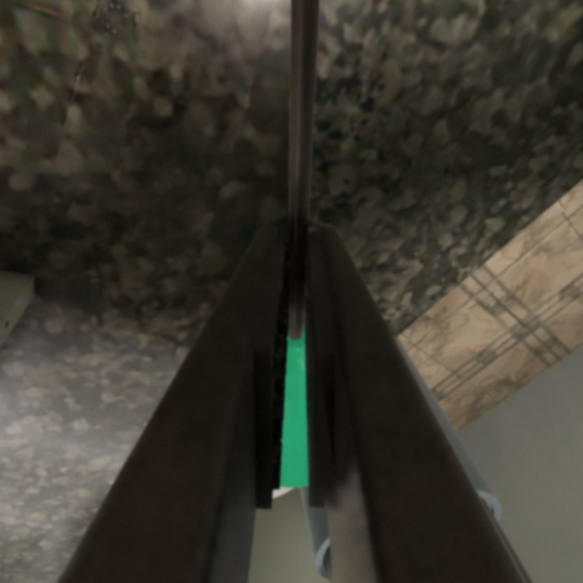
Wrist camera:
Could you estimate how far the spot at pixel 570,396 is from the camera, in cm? 157 cm
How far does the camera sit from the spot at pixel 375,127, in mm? 170 mm
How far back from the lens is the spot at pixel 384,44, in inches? 6 in
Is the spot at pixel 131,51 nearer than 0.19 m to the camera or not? yes
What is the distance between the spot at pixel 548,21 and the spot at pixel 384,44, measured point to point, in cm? 7 cm
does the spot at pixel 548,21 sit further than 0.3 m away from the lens no
